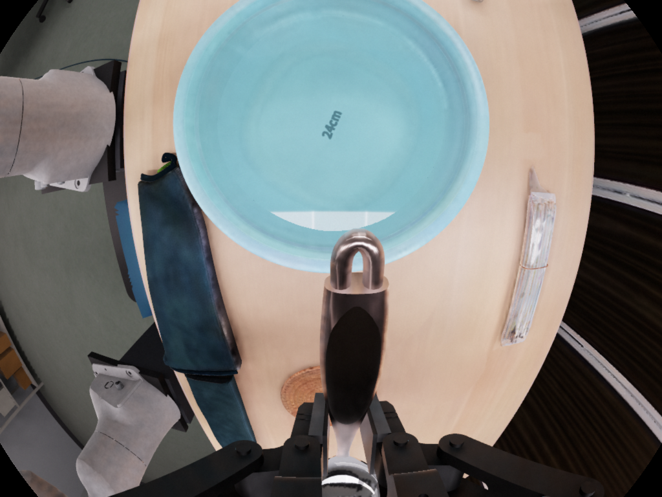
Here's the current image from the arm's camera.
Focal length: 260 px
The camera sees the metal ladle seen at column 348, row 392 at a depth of 7 cm.
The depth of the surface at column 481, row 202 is 28 cm.
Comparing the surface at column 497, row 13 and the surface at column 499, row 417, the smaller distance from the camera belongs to the surface at column 497, row 13.
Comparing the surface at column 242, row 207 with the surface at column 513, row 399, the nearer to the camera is the surface at column 242, row 207.
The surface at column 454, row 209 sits 19 cm from the camera.
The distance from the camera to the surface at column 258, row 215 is 22 cm.
